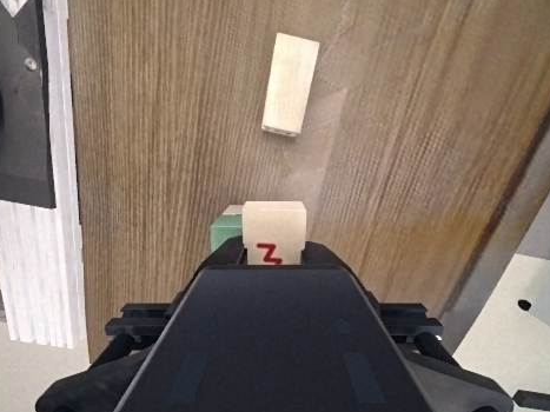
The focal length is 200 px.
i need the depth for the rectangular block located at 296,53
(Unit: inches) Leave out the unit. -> 5.3
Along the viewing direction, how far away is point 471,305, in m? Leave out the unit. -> 0.234
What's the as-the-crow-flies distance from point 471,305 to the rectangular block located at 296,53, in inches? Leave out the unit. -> 12.9
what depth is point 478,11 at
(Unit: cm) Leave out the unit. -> 15.3
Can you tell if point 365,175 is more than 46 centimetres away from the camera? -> No
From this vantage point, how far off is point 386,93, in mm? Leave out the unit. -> 169
